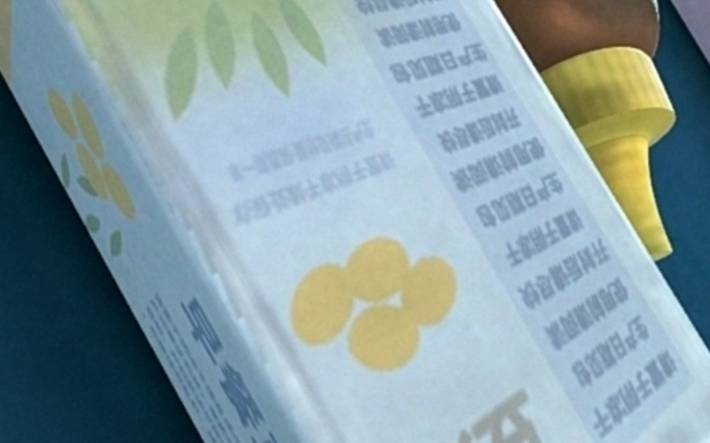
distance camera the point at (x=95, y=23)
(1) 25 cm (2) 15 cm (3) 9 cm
3
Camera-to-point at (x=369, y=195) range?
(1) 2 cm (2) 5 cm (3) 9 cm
3
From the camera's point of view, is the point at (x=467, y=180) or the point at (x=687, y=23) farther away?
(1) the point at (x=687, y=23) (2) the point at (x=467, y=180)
1
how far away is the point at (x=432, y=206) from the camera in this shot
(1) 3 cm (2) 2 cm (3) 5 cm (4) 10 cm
4
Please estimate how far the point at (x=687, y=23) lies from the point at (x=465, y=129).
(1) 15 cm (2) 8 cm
1
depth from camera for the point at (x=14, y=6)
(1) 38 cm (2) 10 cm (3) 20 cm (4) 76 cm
2
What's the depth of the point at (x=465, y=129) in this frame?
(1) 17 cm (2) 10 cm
2
